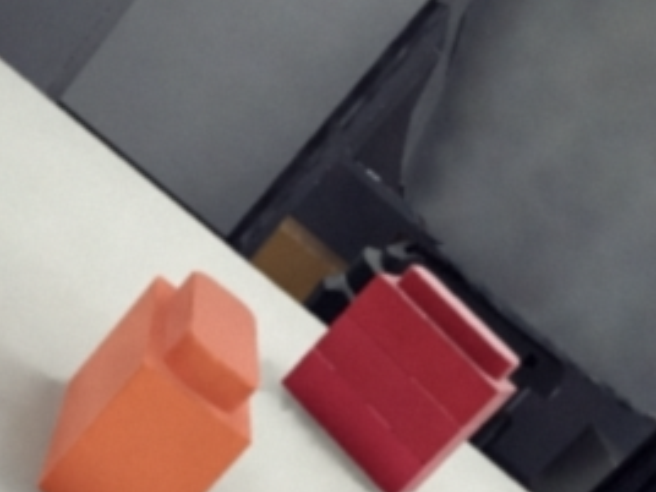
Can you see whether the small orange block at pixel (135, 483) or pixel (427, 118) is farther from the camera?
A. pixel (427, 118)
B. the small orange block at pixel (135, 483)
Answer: A
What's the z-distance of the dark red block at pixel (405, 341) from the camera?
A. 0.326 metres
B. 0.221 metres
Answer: B
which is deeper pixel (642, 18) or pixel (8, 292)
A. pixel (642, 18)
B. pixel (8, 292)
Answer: A
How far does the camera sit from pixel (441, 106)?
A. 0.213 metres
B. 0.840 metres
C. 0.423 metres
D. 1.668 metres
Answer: C
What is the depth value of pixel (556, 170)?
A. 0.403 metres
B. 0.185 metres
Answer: A
